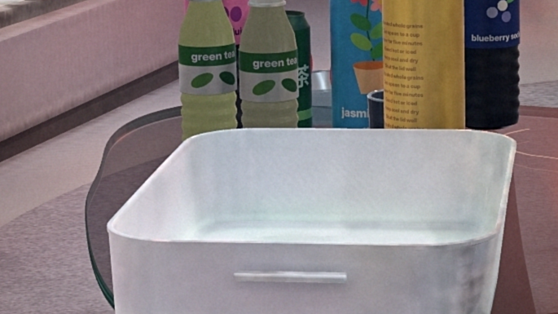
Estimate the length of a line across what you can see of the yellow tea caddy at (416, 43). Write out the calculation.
Real span ≈ 6.5 cm
Opposite edges: (383, 43), (464, 43)
Span in pixels = 464 − 383 = 81 px
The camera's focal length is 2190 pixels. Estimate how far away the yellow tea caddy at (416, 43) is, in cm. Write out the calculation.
Depth = focal length × real span / span in pixels = 2190 × 6.5 / 81 = 175.7 cm
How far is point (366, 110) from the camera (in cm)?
200.6
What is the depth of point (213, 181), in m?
1.71
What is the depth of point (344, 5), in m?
2.00
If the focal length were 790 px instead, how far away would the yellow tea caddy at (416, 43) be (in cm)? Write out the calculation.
Depth = focal length × real span / span in pixels = 790 × 6.5 / 81 = 63.4 cm
